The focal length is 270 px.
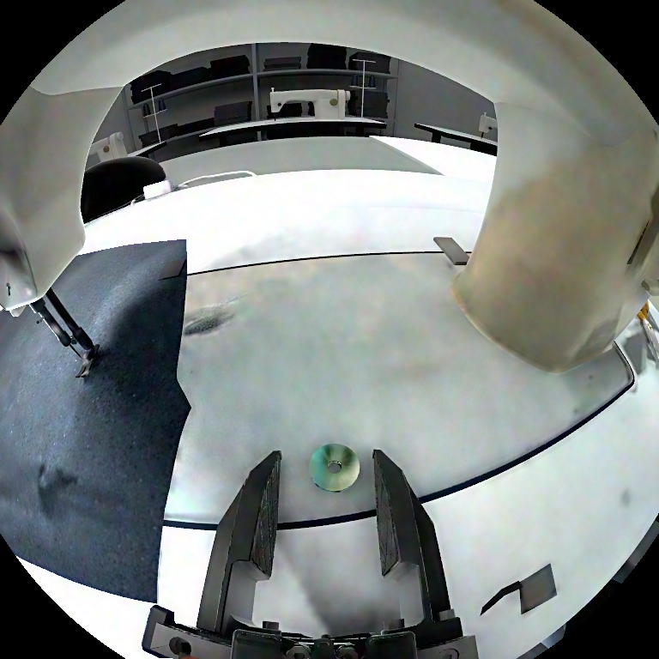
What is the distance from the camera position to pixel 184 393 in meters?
0.127

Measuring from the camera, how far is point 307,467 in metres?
0.106

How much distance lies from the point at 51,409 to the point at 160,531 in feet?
0.407

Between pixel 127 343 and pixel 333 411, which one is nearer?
pixel 333 411

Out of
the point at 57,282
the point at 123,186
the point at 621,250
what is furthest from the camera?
the point at 123,186

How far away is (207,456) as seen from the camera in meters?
0.106

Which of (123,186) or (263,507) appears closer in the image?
(263,507)

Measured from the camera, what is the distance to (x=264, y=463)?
9.2 centimetres

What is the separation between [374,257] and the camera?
8.31 inches

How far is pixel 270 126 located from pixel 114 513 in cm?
179.1

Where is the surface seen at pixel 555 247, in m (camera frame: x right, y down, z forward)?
(0.110, -0.040, 0.093)

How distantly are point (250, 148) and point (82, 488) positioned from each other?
86.1 cm

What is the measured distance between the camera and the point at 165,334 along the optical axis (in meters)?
0.153

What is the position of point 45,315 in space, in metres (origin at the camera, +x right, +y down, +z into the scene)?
(-0.163, -0.008, 0.090)

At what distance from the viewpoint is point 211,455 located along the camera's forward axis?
10.6 centimetres

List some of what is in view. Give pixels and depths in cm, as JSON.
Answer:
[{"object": "pale green bobbin", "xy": [334, 483], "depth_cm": 9.4}]

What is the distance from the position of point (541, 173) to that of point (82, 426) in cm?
27.8

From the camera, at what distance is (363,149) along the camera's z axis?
1.938 ft
